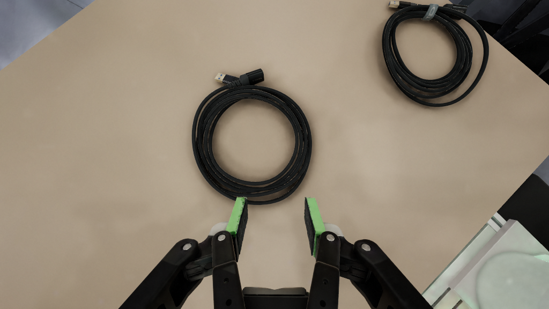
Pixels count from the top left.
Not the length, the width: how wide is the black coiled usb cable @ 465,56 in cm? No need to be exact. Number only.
14
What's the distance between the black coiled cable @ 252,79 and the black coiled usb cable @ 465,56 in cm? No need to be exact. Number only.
30
